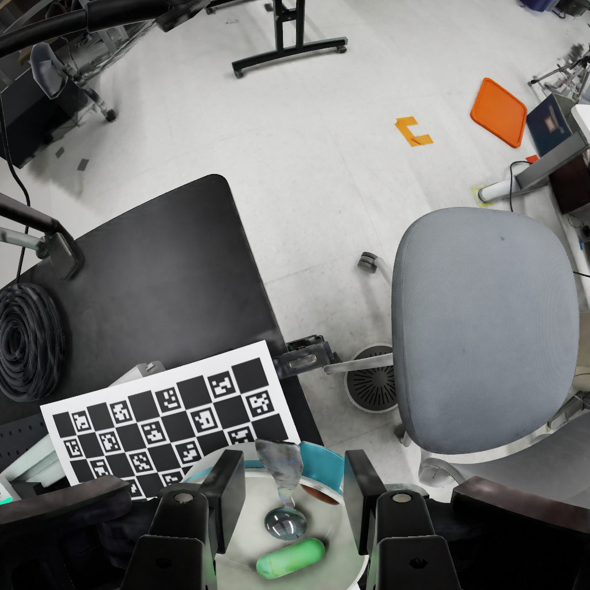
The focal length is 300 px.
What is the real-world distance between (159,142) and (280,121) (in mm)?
526

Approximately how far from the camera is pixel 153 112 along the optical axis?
112.5 centimetres

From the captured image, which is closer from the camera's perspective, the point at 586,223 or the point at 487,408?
the point at 487,408

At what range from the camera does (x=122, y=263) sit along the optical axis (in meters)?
0.253

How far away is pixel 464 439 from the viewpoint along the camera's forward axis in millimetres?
464

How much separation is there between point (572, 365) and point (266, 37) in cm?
184.2

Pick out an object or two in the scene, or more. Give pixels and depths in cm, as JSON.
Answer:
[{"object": "gray office chair", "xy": [490, 286], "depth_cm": 47.9}, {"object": "orange tray", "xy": [500, 120], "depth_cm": 112.1}, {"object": "toy cucumber", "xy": [304, 558], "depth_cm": 15.5}]

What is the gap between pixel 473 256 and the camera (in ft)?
1.577

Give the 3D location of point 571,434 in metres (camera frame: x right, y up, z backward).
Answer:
(0.541, -0.273, -0.371)

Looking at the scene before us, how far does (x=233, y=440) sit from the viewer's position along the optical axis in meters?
0.187

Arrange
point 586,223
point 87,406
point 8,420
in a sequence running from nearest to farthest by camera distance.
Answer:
1. point 87,406
2. point 8,420
3. point 586,223

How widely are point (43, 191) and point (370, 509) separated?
173.7 cm

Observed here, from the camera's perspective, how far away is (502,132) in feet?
3.644

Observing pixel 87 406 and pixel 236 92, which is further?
pixel 236 92

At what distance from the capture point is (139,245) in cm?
25.5

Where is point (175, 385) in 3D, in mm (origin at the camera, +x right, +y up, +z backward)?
(-81, -61, -188)

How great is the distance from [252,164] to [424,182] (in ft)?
2.256

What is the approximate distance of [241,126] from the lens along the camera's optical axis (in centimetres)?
110.9
